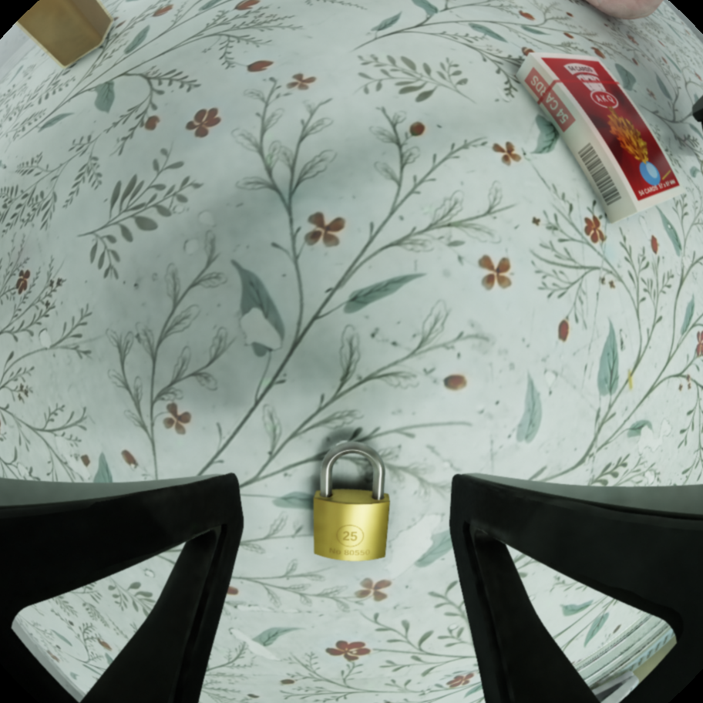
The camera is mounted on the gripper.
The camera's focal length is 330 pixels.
Depth estimate for the brass padlock at [354, 528], please. Use mm. Spell it out.
Answer: Ninety-five millimetres
is the red card box at [594, 119] closer than 50 millimetres to the camera
True or false?
Answer: False
what's the real distance the spot at [422, 272] to the red card box at [594, 119]
Use mm. Spell it out.
Answer: One hundred ten millimetres
Tell me how far it is between the spot at [324, 396] and the brass padlock at [354, 528]. Use mm. Spell it out.
Answer: Forty-five millimetres
Give me the depth of the spot at [504, 472]. Use mm. Spell it out.
Answer: One hundred seven millimetres
